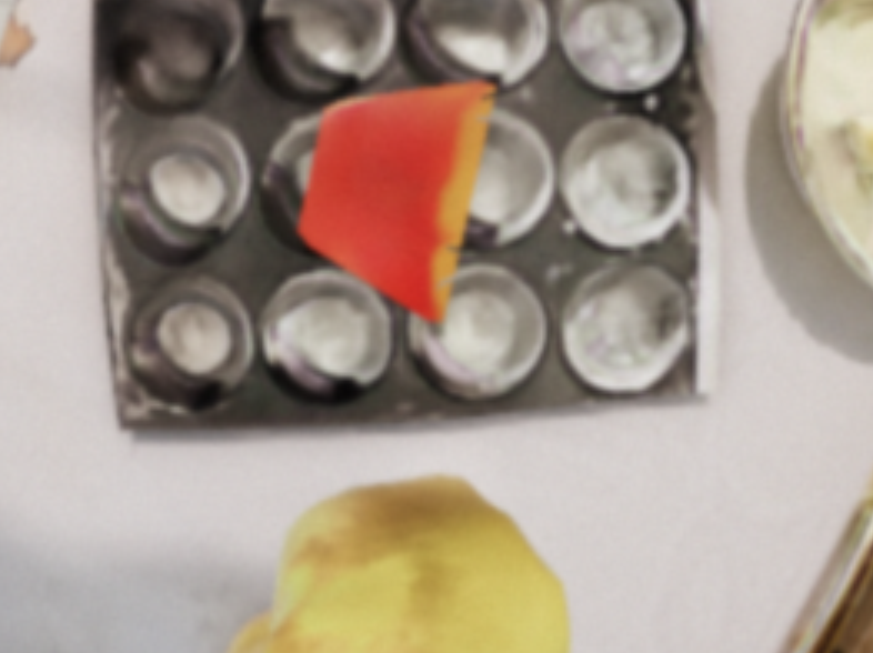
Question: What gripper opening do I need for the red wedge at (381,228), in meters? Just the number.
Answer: 0.09

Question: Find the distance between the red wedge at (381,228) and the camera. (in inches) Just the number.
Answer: 16

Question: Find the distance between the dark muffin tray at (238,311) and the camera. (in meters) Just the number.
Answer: 0.41

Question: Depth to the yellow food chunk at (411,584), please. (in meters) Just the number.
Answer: 0.09

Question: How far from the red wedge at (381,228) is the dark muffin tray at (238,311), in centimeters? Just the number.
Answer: 9

